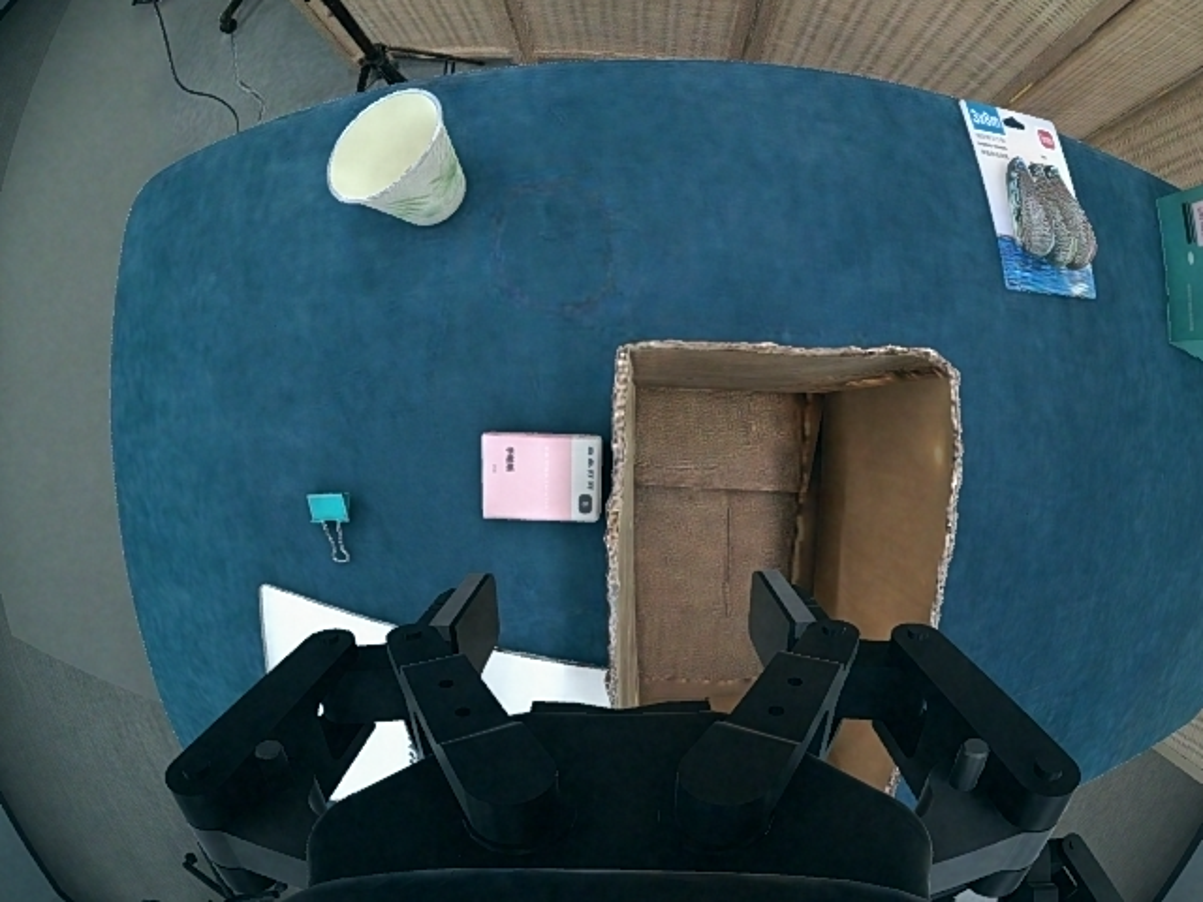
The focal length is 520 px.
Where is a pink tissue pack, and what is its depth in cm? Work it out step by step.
Position in the image: (561, 483)
Opposite edges: (483, 474), (601, 478)
Apparent span = √((601 - 483)² + (478 - 474)²) = 118 px
Real span ≈ 7.3 cm
Distance from the camera = focal length · real span / apparent span = 520 · 7.3 / 118 = 32.2 cm
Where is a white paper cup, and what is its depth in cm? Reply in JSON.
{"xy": [427, 185], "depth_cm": 27.5}
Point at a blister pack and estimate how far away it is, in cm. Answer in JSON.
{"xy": [1031, 218], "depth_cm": 28.5}
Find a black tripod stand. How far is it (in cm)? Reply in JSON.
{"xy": [380, 62], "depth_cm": 65.3}
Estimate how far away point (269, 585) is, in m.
0.358
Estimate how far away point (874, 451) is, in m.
0.244
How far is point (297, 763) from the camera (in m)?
0.068
